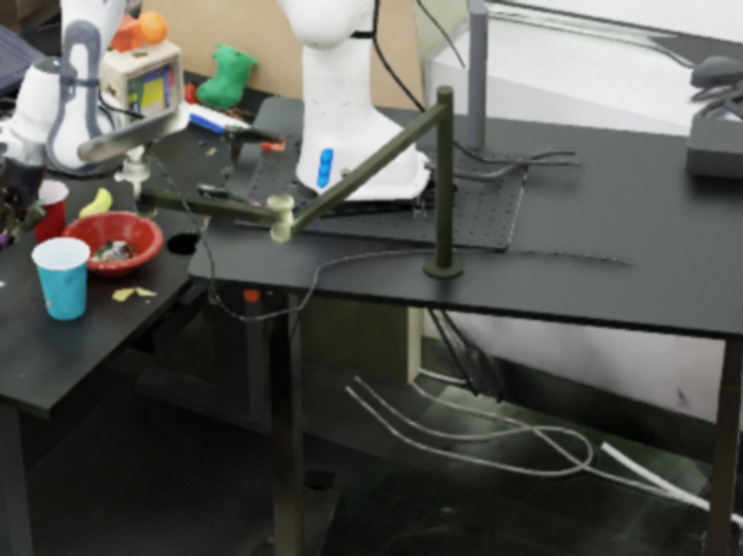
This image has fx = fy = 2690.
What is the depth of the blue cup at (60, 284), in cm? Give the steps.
Actual size ~ 13.9 cm
Edges: (60, 237), (60, 319)
Size in pixels = 319 - 237 = 82 px
Depth = focal length * actual size / size in pixels = 2690 * 13.9 / 82 = 456.0 cm
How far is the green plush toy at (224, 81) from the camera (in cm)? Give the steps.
Actual size ~ 11.6 cm
Edges: (214, 107), (238, 51)
Size in pixels = sqrt((238 - 214)**2 + (107 - 51)**2) = 61 px
Depth = focal length * actual size / size in pixels = 2690 * 11.6 / 61 = 511.5 cm
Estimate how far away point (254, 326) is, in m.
5.416
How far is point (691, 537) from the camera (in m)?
5.274
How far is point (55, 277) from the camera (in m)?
4.496
